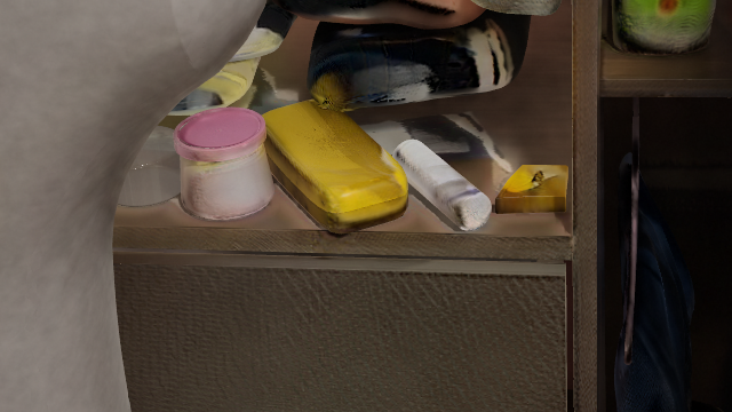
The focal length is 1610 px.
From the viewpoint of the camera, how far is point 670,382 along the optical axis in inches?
50.21

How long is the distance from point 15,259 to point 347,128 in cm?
70.5

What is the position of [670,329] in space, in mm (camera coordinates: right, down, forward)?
(256, 103, 1352)

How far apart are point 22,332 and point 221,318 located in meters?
0.65

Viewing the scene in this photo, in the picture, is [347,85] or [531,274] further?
[347,85]

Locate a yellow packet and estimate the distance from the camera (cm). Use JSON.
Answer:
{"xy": [516, 193], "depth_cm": 114.9}

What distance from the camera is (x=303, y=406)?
4.026ft

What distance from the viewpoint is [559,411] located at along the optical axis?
3.911 ft

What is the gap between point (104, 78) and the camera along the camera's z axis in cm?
47.4

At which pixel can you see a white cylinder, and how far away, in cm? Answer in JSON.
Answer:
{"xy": [431, 181], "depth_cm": 115.3}

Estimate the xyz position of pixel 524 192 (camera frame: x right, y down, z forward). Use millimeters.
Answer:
(113, -9, 1149)

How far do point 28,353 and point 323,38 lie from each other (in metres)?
0.77

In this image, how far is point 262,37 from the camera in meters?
1.23

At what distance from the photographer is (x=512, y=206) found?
3.769ft

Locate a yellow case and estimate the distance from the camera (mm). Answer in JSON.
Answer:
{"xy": [304, 160], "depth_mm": 1170}

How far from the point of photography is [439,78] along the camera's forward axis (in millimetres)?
1193

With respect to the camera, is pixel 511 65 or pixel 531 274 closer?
pixel 531 274

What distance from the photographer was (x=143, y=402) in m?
1.25

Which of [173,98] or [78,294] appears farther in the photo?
[78,294]

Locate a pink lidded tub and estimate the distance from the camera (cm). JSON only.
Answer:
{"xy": [225, 185], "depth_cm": 115.6}

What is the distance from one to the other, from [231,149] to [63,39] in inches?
26.76
